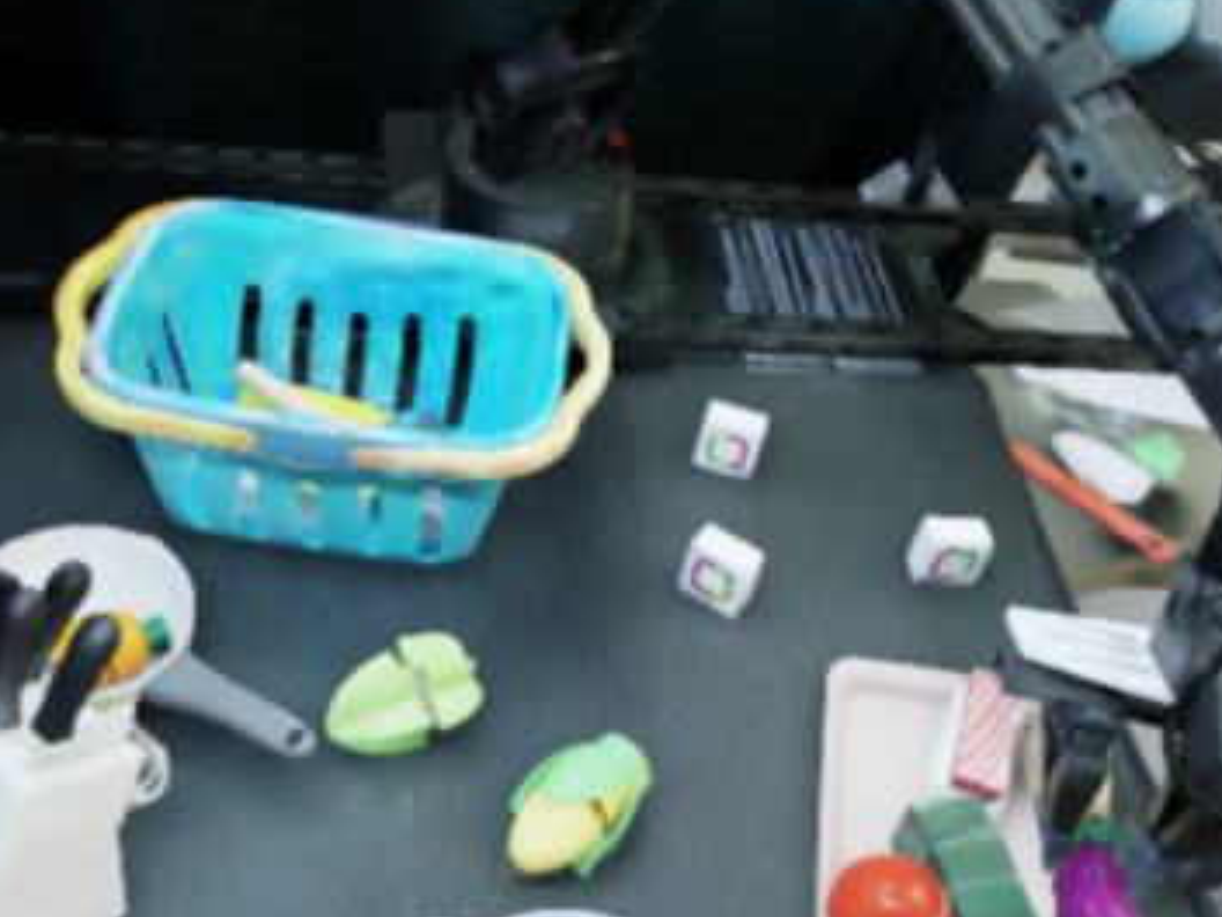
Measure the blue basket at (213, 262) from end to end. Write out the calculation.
Actual span ≈ 26.9 cm
Edges: (59, 343), (583, 418)
Span in the image = √((583 − 59)² + (418 − 343)²) = 529 px
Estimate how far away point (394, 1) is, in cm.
103.8
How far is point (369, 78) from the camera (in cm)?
109.0
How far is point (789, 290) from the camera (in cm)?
104.8
